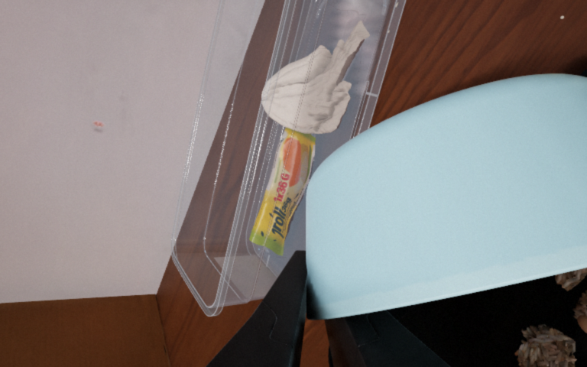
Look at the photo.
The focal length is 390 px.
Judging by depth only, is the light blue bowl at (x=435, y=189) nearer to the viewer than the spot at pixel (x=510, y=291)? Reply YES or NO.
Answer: YES
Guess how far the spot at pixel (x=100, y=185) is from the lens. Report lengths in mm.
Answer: 583 mm
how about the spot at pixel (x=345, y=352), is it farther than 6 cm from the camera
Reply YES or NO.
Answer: YES
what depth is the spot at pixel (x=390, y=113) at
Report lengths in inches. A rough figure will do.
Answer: 13 in
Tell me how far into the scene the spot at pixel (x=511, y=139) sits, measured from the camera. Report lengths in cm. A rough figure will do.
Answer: 8 cm
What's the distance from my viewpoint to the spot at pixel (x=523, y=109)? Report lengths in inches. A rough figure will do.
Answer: 3 in
